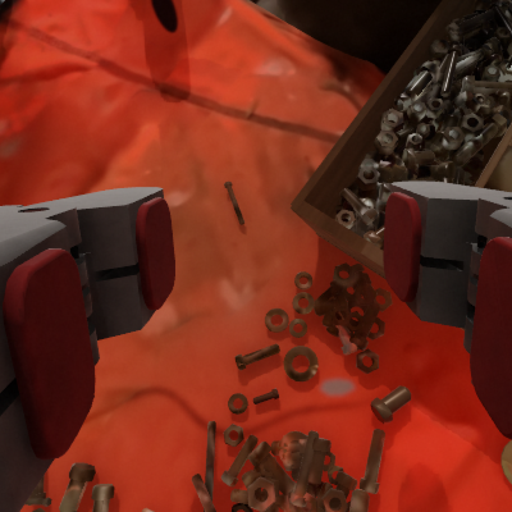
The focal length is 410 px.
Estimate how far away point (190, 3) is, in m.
0.287
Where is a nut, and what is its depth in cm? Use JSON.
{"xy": [259, 483], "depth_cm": 18.3}
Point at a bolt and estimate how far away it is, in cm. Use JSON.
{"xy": [366, 481], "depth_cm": 18.9}
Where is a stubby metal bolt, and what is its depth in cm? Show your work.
Pixel: (376, 405)
Opposite edges: (375, 415), (409, 390)
Apparent size = sqrt((409 - 375)^2 + (415 - 390)^2) = 42 px
Real size ≈ 2.1 cm
Depth = focal length * real size / apparent size = 410 * 2.1 / 42 = 20.5 cm
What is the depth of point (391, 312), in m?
0.224
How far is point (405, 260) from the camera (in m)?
0.118
